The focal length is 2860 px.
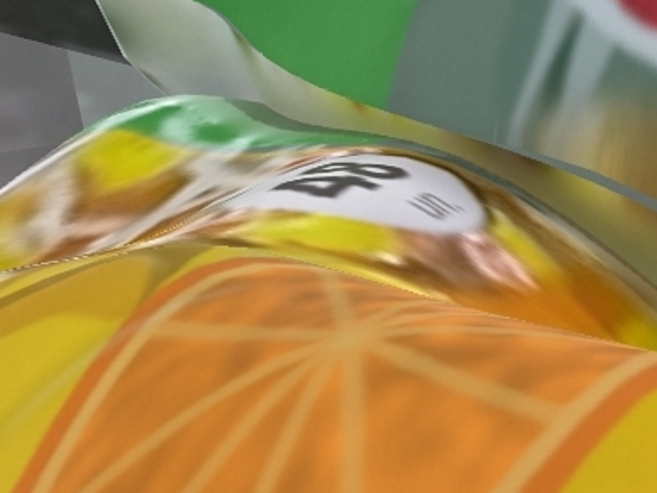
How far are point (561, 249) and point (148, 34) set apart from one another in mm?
92

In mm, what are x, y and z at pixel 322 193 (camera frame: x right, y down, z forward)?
(-1, -6, 339)

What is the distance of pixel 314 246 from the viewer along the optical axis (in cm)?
32.3

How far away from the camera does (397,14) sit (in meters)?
0.38

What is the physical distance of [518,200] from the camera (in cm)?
35.9

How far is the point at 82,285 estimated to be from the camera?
0.967 feet

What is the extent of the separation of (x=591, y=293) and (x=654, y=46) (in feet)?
0.12

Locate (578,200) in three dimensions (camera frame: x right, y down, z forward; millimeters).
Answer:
(31, -6, 359)

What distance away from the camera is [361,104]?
375 mm

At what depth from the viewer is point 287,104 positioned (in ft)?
1.28

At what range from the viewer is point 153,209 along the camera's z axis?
0.38 meters

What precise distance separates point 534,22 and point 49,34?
0.12 m

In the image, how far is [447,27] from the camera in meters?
0.37

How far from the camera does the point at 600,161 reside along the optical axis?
1.163ft

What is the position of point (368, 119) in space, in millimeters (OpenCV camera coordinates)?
(5, -17, 376)
